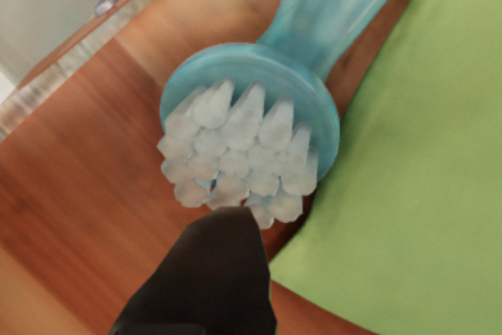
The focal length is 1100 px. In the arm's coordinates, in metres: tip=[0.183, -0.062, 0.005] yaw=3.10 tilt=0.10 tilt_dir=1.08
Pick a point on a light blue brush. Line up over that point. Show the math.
Light blue brush: pixel (268, 108)
Where the gripper would land: (417, 135)
Gap right in the picture ~ -0.031 m
Gap up in the picture ~ 0.010 m
Picture right, in the arm's axes = (cos(yaw), sin(yaw)) = (cos(3.10), sin(3.10)) = (-0.999, 0.042)
Picture up, in the arm's axes = (-sin(yaw), cos(yaw)) = (-0.042, -0.999)
Move = gap right * picture right + gap up * picture up = -0.031 * (-0.999, 0.042) + 0.010 * (-0.042, -0.999) = (0.031, -0.011) m
Goal = tip + move = (0.183, -0.062) + (0.031, -0.011) = (0.214, -0.073) m
Length of the move = sqrt(0.031**2 + (-0.011)**2) = 0.033 m
Lined up before the move (within 0.02 m)? 0.033 >= 0.02, so no
